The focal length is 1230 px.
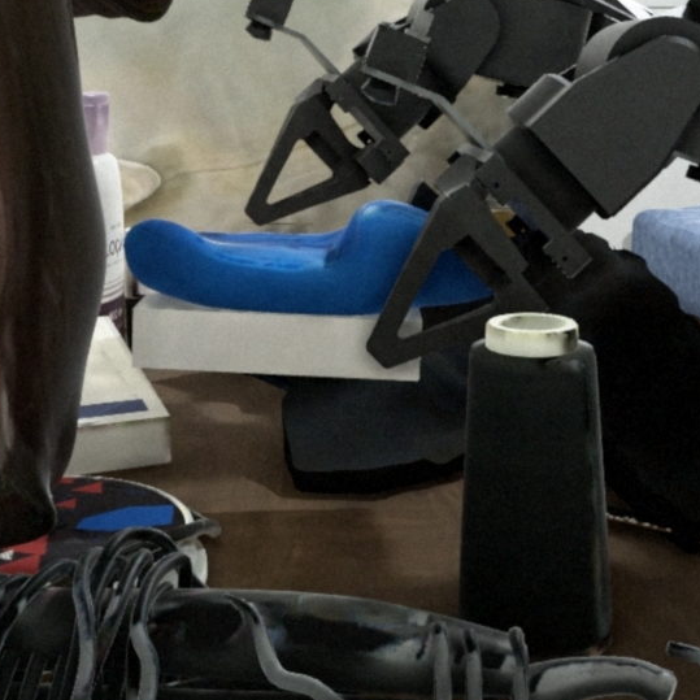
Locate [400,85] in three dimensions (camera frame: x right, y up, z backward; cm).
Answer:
(2.3, 12.1, -55.3)

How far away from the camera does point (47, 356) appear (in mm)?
437

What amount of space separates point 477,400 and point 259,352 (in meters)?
0.152

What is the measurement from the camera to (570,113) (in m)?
0.535

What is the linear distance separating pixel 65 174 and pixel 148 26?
1.701 ft

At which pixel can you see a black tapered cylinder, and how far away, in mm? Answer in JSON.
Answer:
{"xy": [535, 559], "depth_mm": 432}

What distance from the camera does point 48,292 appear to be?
0.433 metres

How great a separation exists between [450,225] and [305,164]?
1.369 feet

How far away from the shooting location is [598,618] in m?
0.444

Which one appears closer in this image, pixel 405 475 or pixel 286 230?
pixel 405 475

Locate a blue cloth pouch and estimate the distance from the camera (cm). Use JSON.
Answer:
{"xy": [379, 247], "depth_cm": 55.1}

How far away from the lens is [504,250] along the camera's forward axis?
0.528 metres

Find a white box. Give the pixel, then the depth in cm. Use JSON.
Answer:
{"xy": [166, 318], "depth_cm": 55.8}

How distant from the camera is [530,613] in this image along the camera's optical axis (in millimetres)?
436

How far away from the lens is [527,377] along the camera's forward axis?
42.2 centimetres

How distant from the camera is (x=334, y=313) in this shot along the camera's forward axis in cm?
56.1

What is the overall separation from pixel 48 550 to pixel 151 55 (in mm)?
525

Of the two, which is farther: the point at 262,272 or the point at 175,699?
the point at 262,272

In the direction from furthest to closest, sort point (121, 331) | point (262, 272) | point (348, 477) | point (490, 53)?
point (121, 331)
point (490, 53)
point (348, 477)
point (262, 272)

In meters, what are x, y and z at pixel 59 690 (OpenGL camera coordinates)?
(-0.084, -0.098, -0.369)
